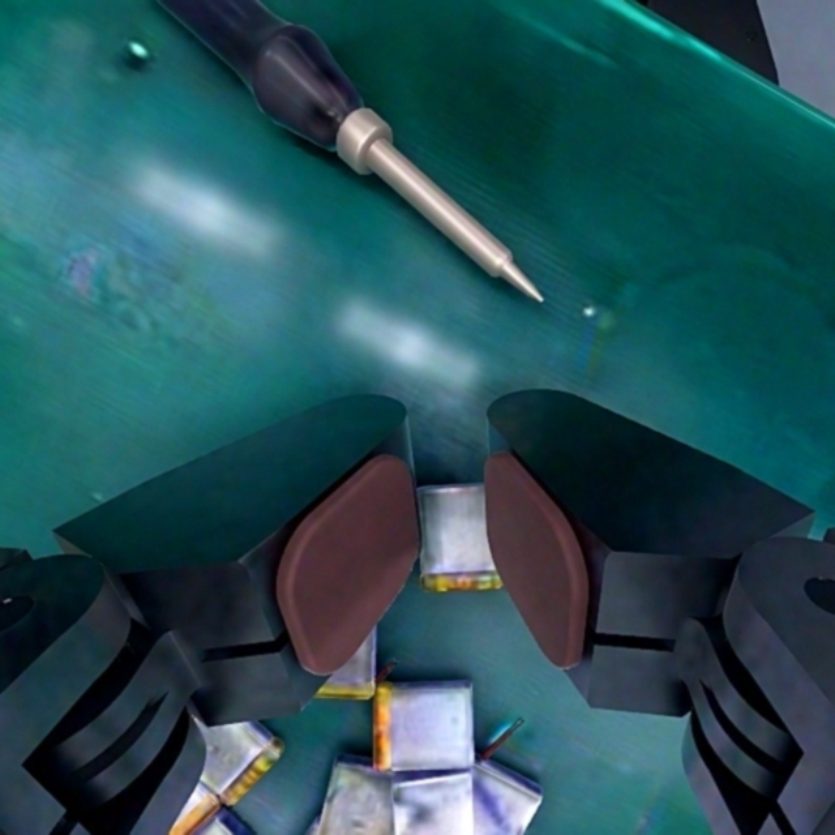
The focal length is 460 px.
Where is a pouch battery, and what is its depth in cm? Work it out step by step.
Pixel: (407, 723)
Endpoints: (373, 726), (473, 725)
Span in pixels = √((473 − 373)² + (726 − 725)²) = 100 px
True span ≈ 2.5 cm
Distance = focal length × true span ÷ span in pixels = 460 × 2.5 ÷ 100 = 11.5 cm
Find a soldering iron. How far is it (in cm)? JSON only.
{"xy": [312, 93], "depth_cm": 9.5}
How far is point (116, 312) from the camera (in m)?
0.116
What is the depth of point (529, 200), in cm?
11.4
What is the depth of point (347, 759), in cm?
11.8
